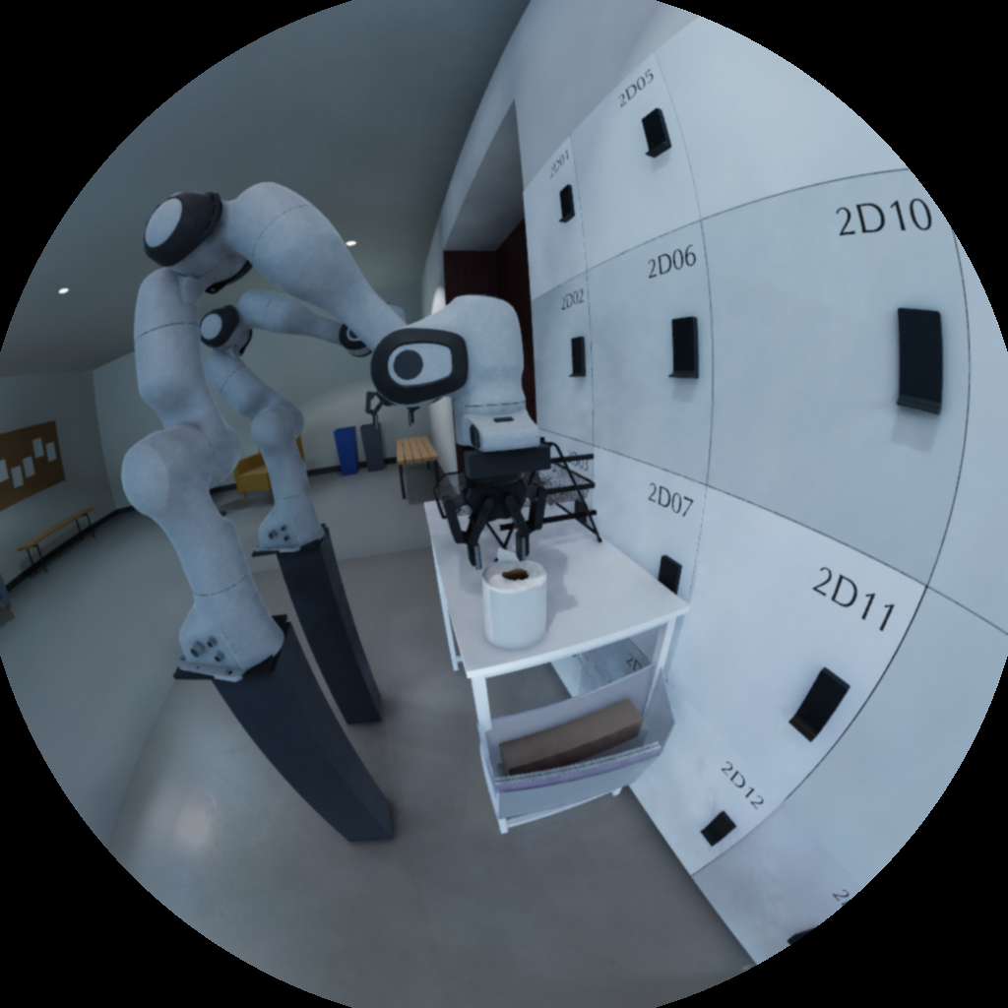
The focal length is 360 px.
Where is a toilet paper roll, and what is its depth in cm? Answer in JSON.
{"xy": [523, 603], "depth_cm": 48.9}
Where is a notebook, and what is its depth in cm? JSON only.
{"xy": [543, 781], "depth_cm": 47.9}
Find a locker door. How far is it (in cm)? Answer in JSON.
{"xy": [847, 466], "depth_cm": 28.1}
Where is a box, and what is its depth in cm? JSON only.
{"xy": [599, 727], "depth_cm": 56.9}
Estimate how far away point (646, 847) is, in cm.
63.4
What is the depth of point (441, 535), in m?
0.94
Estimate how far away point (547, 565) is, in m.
0.76
